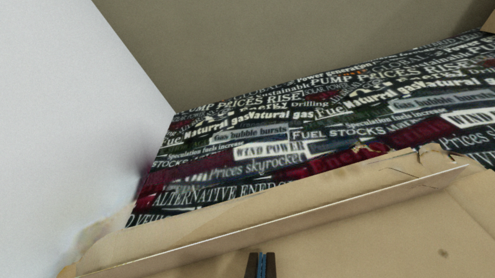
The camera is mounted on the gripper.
sideways + vertical offset from gripper axis to pixel (284, 181)
Measure in millimetres. Number only. Positive means right and down.
+25, -31
sideways + vertical offset from gripper axis to pixel (68, 76)
Measure in millimetres. Number only. Use signs: + is right and down.
-269, -176
Is it a move to the right to line the TCP up with the tan cardboard seen at (117, 241)?
no
Along the approach direction, how far must the gripper still advance to reach the tan cardboard seen at (117, 241) (millimetres)? Number only.
52
